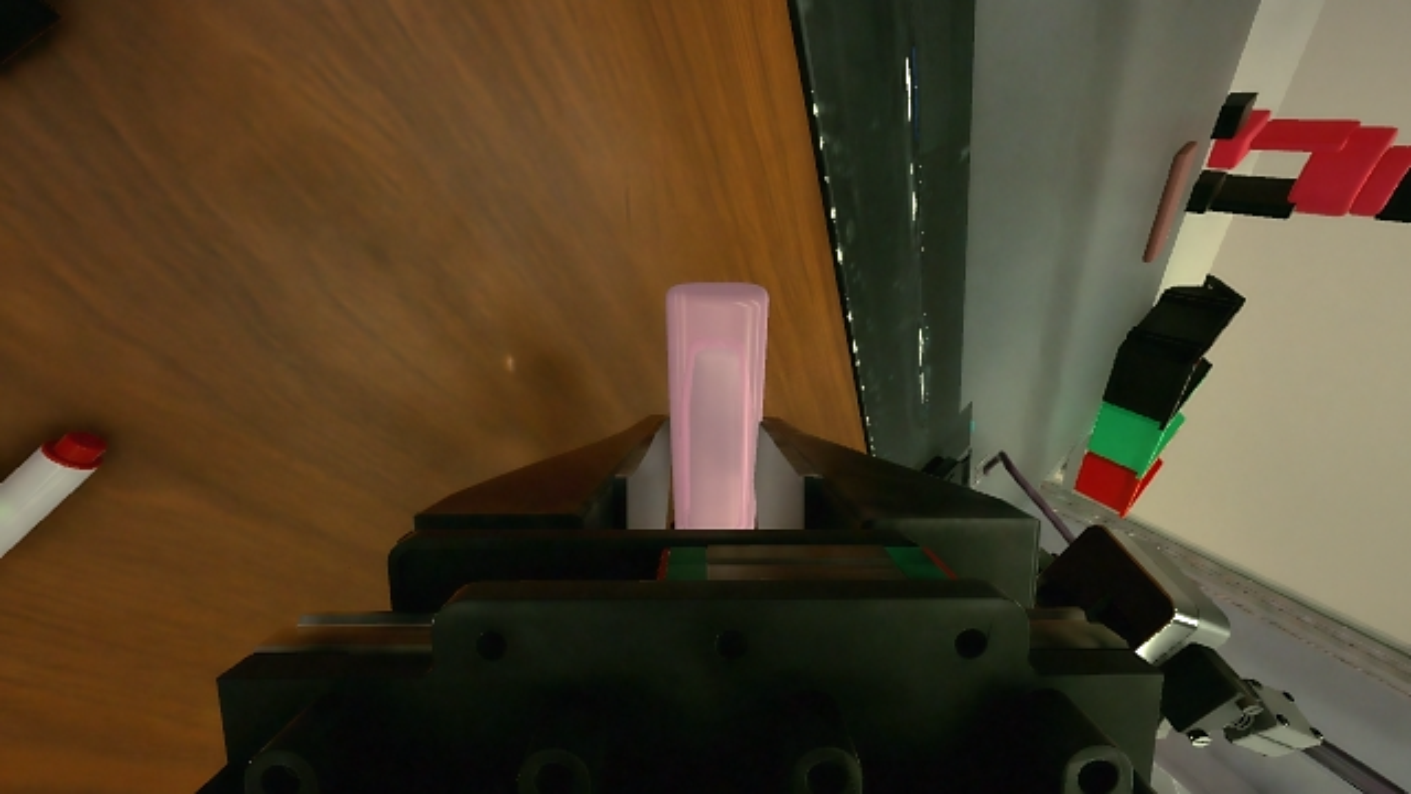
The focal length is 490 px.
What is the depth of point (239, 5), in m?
0.108
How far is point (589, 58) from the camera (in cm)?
15.3
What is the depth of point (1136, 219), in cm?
51.2
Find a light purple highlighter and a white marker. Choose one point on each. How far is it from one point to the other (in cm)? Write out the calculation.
Light purple highlighter: at (697, 371), depth ≈ 11.2 cm
White marker: at (65, 466), depth ≈ 11.3 cm
Gap in the image plane ≈ 14.6 cm
Depth gap = 11.3 − 11.2 = 0.1 cm
Distance = √(gap in the image plane² + depth gap²) = √(14.6² + 0.1²) = 14.6 cm
